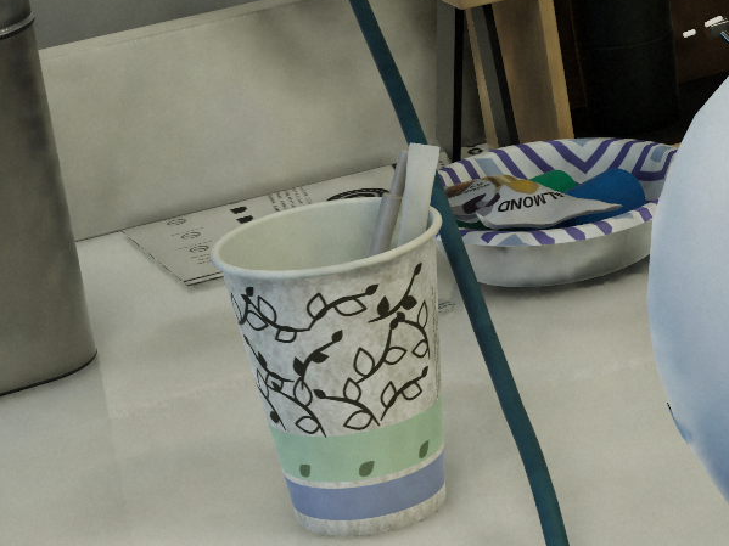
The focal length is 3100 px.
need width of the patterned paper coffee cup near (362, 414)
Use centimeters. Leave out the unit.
7

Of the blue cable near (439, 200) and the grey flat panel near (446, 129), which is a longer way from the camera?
grey flat panel

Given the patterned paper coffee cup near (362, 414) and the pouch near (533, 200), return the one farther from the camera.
pouch

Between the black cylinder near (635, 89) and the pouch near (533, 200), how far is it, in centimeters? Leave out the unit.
21

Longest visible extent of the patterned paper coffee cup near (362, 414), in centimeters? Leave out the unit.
13

